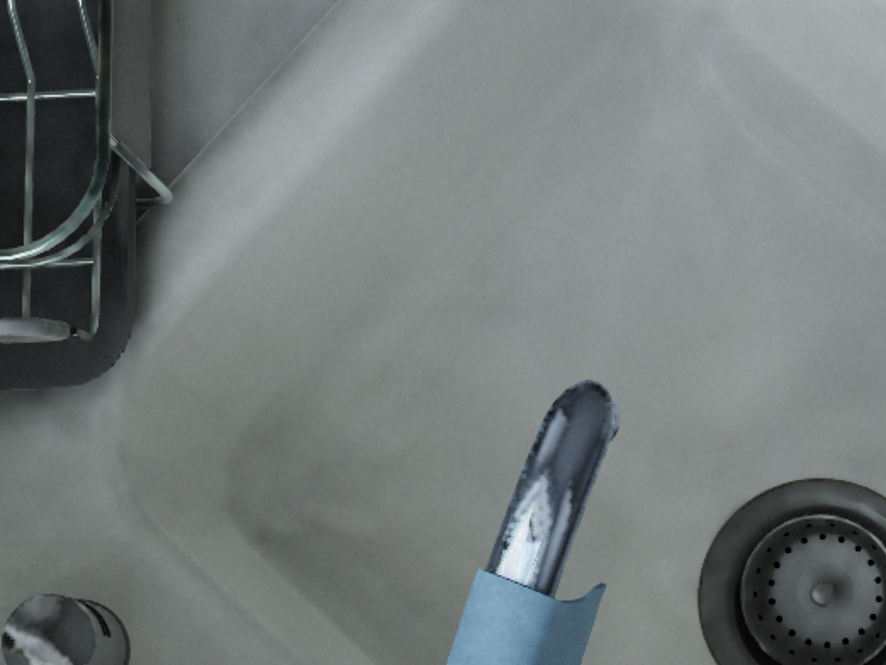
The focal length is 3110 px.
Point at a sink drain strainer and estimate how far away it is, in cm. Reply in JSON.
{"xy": [808, 570], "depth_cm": 153.4}
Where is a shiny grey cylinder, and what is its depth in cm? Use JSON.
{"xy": [67, 633], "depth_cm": 128.5}
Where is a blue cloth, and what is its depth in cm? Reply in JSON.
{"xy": [496, 660], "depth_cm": 118.2}
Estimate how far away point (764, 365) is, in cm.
152.2
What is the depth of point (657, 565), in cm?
151.3
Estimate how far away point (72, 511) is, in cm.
135.0
